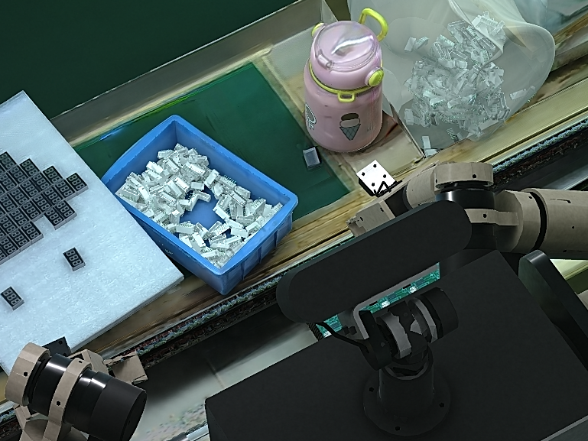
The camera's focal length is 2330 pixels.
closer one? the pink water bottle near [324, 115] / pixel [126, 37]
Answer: The pink water bottle near [324, 115].
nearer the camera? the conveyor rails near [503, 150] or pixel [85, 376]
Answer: Pixel [85, 376].
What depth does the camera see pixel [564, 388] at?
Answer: 6.2 ft.
